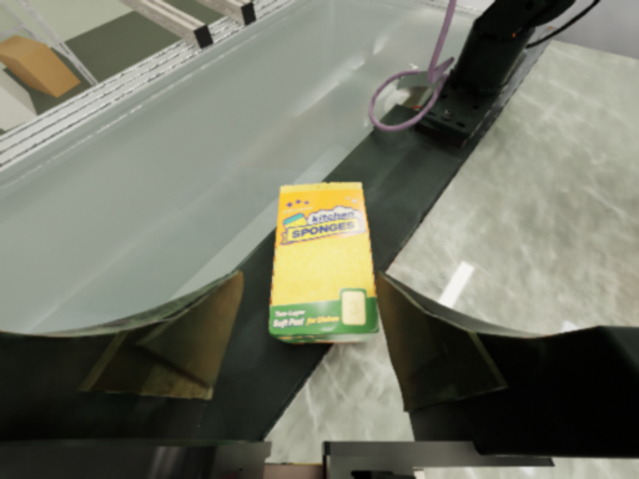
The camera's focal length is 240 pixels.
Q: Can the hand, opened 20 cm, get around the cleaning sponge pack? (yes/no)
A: Yes.
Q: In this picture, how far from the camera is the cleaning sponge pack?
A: 15.6 cm.
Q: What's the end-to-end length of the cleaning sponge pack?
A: 12.8 cm.
